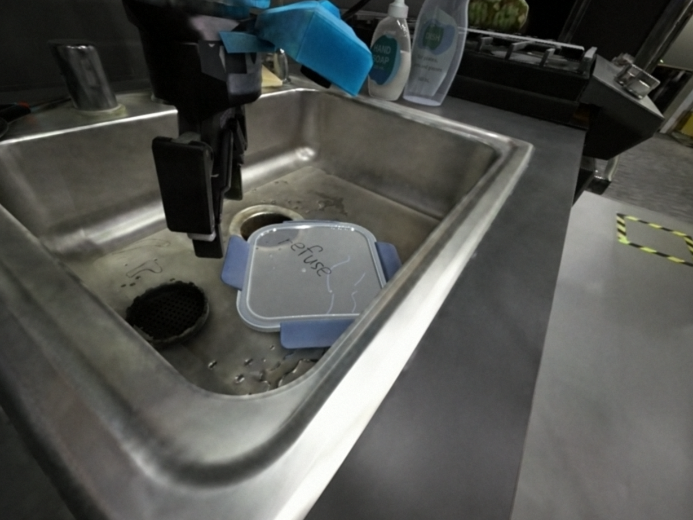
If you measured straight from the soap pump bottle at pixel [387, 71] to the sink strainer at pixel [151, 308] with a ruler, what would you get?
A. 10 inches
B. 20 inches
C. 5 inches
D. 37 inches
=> B.
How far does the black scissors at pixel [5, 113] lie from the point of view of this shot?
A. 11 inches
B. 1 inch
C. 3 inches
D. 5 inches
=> A.
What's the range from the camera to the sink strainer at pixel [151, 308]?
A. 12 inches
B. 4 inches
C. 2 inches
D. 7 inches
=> A.
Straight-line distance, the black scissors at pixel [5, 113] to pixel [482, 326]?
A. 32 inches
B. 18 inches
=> B.
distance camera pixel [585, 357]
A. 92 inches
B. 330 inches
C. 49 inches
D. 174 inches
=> C.
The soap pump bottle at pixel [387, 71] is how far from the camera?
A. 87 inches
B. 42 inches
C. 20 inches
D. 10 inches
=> C.
